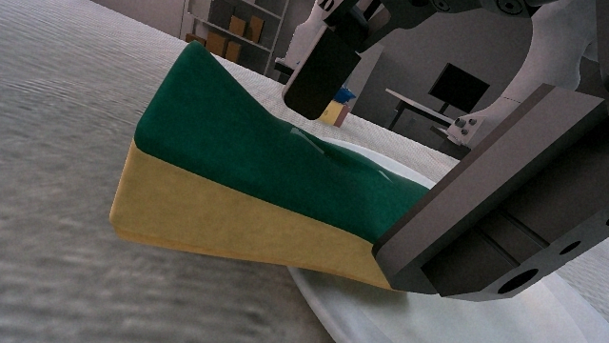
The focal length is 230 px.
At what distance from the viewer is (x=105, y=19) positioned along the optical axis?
0.255 metres

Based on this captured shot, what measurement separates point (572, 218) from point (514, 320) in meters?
0.110

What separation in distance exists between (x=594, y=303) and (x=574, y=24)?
58.5cm

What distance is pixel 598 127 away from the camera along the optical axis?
29 millimetres

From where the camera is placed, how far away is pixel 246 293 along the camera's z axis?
62mm

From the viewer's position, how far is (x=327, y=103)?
118 mm

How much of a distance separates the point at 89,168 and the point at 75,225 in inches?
1.05

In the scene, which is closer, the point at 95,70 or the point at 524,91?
the point at 95,70

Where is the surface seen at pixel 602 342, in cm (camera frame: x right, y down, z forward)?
(12.2, 7.0, 9.5)

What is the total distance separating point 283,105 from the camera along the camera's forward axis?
254 millimetres

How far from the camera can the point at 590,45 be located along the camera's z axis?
48.3 cm

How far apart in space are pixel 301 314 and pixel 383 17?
0.117 m

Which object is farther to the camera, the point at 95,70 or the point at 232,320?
the point at 95,70

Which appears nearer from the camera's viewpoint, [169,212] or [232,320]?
[169,212]

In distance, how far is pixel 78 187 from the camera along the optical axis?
72 millimetres

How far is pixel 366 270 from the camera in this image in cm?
6.2

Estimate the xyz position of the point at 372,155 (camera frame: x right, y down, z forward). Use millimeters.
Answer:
(56, -13, 191)

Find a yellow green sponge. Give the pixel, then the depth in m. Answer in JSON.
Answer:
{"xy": [296, 213], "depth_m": 0.043}
